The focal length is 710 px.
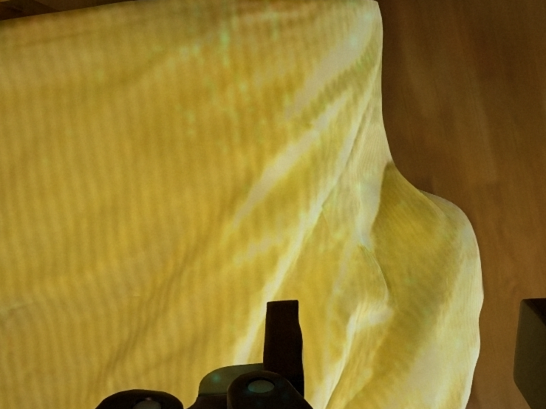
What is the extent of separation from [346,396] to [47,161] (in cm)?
23.0

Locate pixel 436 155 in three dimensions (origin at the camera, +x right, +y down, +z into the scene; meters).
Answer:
(0.283, -0.085, 1.227)

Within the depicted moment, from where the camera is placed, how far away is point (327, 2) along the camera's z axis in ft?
1.481

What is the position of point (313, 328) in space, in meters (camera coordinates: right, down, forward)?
(0.024, 0.073, 0.416)

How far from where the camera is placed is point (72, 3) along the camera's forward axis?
3.914ft

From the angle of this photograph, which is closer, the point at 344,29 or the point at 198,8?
the point at 198,8

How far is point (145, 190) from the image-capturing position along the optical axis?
1.327ft

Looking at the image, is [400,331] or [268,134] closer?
[268,134]

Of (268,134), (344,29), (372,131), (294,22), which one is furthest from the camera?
(372,131)

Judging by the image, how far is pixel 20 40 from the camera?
0.407 m

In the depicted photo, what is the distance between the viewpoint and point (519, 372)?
0.524 ft

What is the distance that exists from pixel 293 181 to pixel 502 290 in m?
0.955

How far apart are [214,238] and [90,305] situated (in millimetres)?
90

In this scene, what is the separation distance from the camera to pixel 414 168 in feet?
4.037

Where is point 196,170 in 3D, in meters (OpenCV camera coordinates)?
(-0.043, -0.019, 0.402)

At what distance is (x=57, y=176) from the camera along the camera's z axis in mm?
408

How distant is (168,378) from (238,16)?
8.41 inches

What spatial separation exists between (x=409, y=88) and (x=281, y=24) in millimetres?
820

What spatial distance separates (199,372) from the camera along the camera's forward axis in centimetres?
39.4

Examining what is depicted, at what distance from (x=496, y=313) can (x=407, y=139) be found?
0.355m

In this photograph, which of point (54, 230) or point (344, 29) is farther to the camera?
point (344, 29)

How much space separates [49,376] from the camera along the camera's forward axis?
1.446 feet

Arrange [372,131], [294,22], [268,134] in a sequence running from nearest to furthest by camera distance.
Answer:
[268,134] → [294,22] → [372,131]
